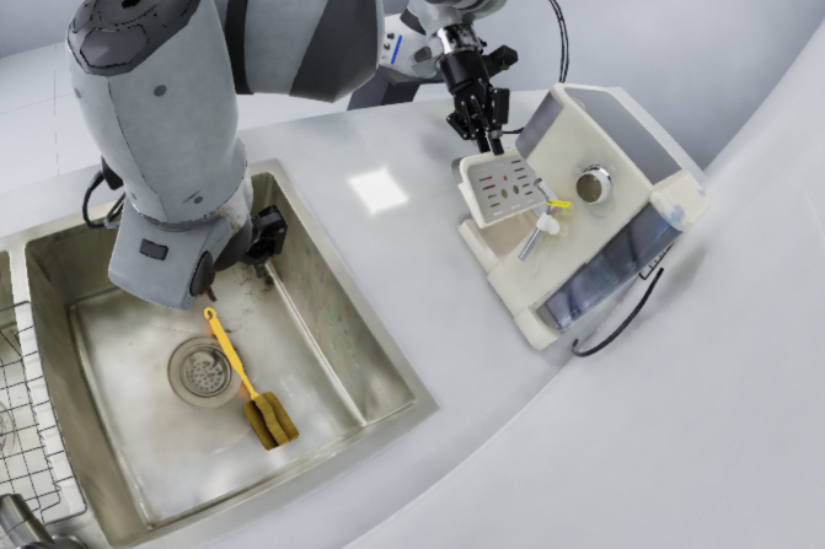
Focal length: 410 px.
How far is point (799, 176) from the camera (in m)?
0.251
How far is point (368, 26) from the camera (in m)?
0.226
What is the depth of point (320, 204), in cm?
58.0
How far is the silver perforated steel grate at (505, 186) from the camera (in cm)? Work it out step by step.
Actual span ≈ 9.0 cm
Opposite edges: (495, 159), (515, 212)
Span in pixels = √((515 − 495)² + (212 − 159)²) = 57 px
Depth = focal length × actual span ÷ span in pixels = 410 × 9.0 ÷ 57 = 64.7 cm
